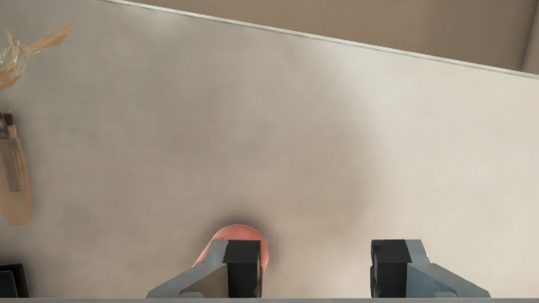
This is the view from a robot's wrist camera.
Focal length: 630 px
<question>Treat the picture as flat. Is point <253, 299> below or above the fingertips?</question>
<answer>below</answer>
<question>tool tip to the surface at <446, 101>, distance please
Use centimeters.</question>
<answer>12.1</answer>
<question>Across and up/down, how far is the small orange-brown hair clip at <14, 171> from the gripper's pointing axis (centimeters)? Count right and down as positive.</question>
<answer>(-14.3, 1.3)</answer>
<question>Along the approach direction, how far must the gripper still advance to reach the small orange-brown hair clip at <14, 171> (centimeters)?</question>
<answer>11.2</answer>
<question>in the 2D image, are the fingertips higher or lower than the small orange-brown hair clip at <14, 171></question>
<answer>lower</answer>
